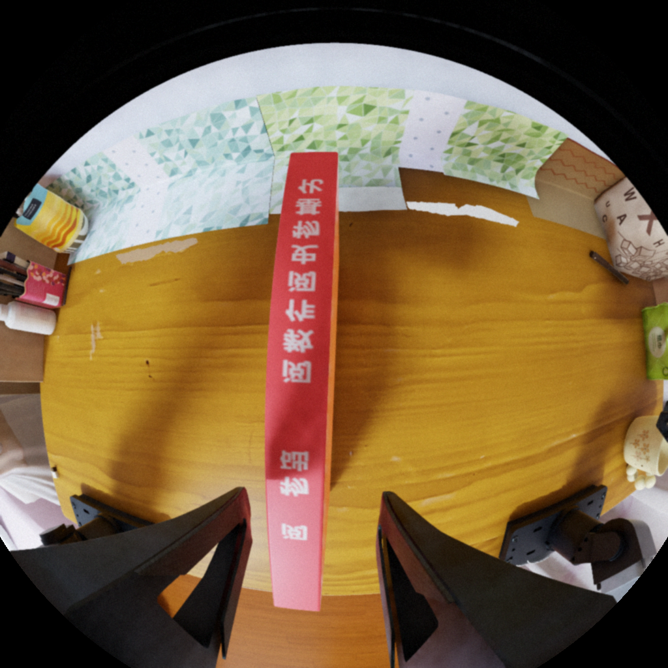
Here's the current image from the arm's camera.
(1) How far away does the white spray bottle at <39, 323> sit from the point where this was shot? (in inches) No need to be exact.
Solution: About 9 inches
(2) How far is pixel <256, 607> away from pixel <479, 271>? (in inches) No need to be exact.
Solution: About 67 inches
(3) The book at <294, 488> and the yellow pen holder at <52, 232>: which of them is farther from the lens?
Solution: The yellow pen holder
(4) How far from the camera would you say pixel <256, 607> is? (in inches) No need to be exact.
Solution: About 33 inches
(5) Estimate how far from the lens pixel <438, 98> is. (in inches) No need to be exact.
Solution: About 7 inches
